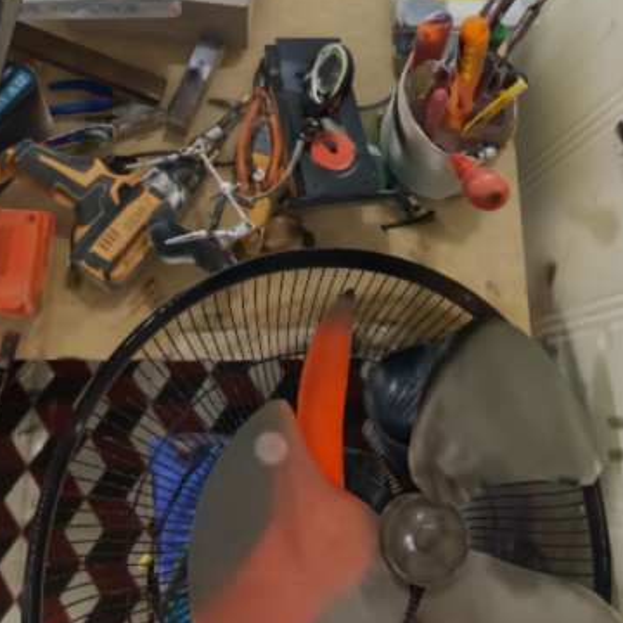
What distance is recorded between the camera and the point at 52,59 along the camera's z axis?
0.676 m

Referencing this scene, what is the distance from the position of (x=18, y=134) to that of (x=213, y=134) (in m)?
0.183

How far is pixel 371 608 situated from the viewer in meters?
0.597

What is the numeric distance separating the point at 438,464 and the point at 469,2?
48.4 cm

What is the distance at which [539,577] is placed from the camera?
2.004ft

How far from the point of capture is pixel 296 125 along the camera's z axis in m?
0.671

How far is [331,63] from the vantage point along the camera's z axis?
0.643m

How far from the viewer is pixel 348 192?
645 mm

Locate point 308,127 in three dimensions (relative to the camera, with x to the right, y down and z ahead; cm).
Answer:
(-0.3, -17.3, 65.3)

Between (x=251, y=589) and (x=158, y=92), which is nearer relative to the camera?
(x=251, y=589)

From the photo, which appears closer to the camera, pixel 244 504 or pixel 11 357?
pixel 244 504

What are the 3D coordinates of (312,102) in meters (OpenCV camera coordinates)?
(0.001, -0.198, 0.659)

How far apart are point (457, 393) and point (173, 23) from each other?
452mm

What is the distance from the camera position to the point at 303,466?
24.03 inches

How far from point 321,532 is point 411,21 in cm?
51.2

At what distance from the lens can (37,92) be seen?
24.83 inches

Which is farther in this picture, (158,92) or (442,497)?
(158,92)
